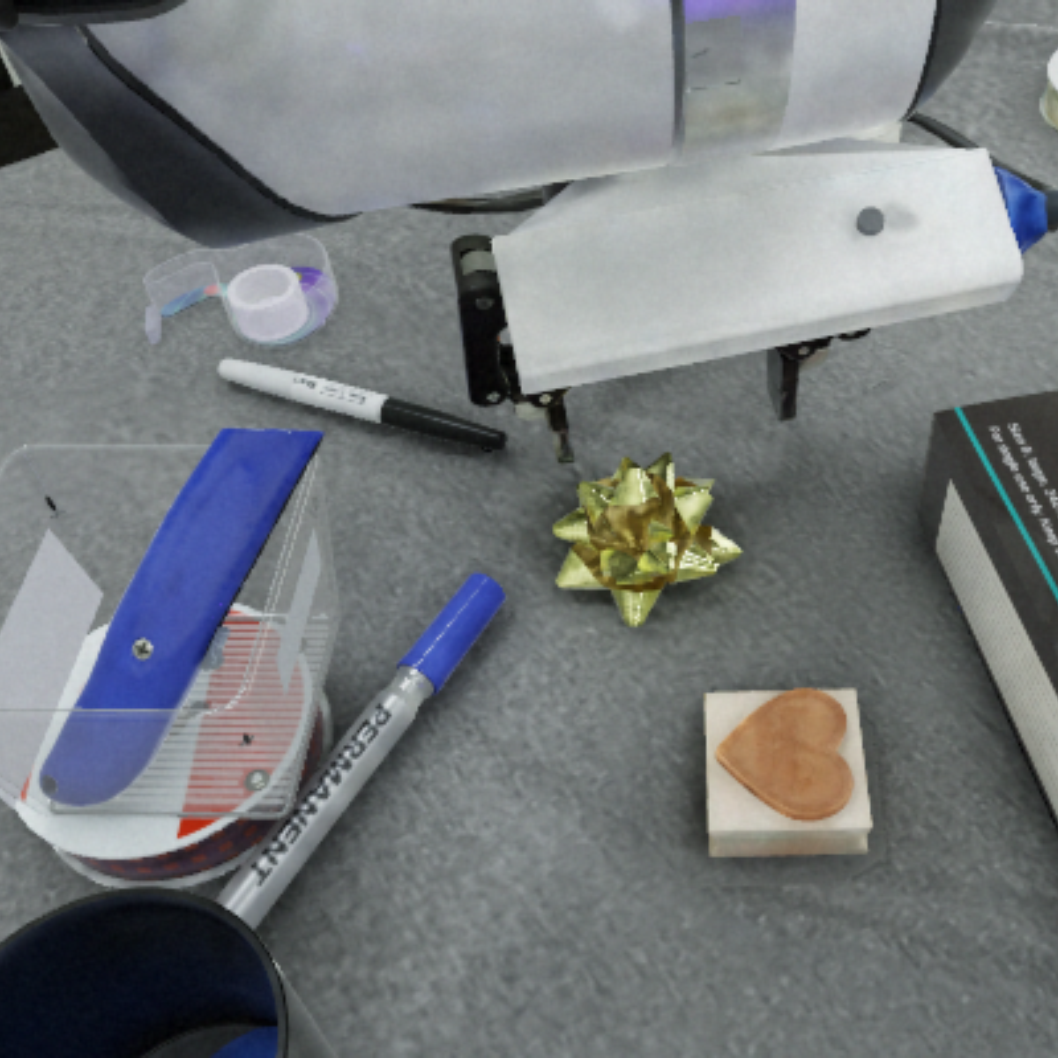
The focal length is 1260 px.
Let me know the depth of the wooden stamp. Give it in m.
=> The scene depth at the wooden stamp is 0.394 m.
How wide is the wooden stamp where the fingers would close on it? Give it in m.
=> Side to side, the width of the wooden stamp is about 0.050 m.
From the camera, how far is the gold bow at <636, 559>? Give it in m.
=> The estimated depth of the gold bow at <636, 559> from the camera is 0.476 m.
